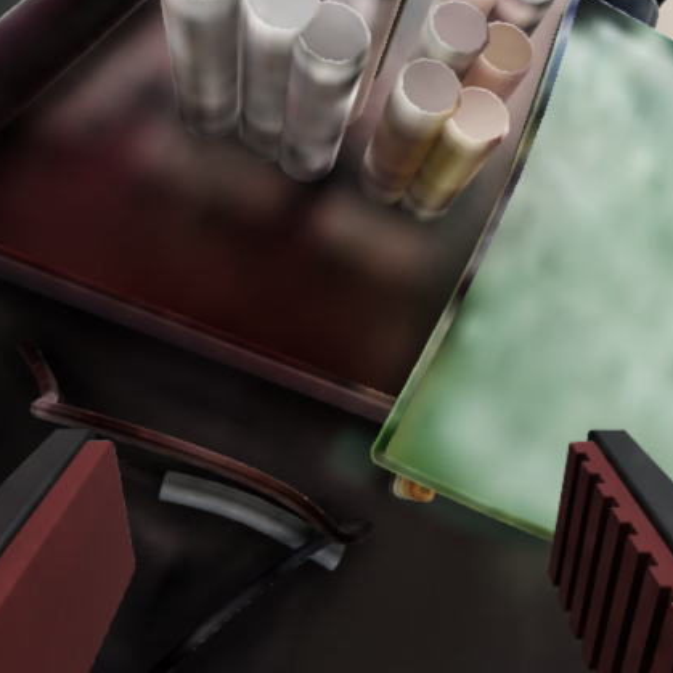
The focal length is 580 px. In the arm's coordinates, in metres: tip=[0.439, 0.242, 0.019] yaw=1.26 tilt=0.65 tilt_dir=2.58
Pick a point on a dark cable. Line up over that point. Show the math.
Dark cable: at (55, 405)
Going straight down, the gripper lands at: (284, 482)
Gap right in the image ≈ -0.050 m
Gap up in the image ≈ 0.016 m
Image right, in the arm's axes = (cos(yaw), sin(yaw)) = (cos(1.26), sin(1.26)) = (0.306, 0.952)
Image up, in the arm's axes = (-sin(yaw), cos(yaw)) = (-0.952, 0.306)
Move = gap right * image right + gap up * image up = -0.050 * (0.306, 0.952) + 0.016 * (-0.952, 0.306) = (-0.031, -0.043) m
New position = tip + move = (0.439, 0.242) + (-0.031, -0.043) = (0.408, 0.199) m
Distance to move = sqrt((-0.031)^2 + (-0.043)^2) = 0.053 m
Lined up before the move (within 0.02 m)? 0.053 >= 0.02, so no
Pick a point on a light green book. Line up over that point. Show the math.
Light green book: at (672, 334)
Going straight down, the gripper lands at: (284, 482)
Gap right in the image ≈ 0.101 m
Gap up in the image ≈ 0.039 m
Image right, in the arm's axes = (cos(yaw), sin(yaw)) = (cos(1.26), sin(1.26)) = (0.306, 0.952)
Image up, in the arm's axes = (-sin(yaw), cos(yaw)) = (-0.952, 0.306)
Move = gap right * image right + gap up * image up = 0.101 * (0.306, 0.952) + 0.039 * (-0.952, 0.306) = (-0.006, 0.108) m
New position = tip + move = (0.439, 0.242) + (-0.006, 0.108) = (0.433, 0.350) m
Distance to move = sqrt((-0.006)^2 + 0.108^2) = 0.108 m
Lined up before the move (within 0.02 m)? 0.108 >= 0.02, so no
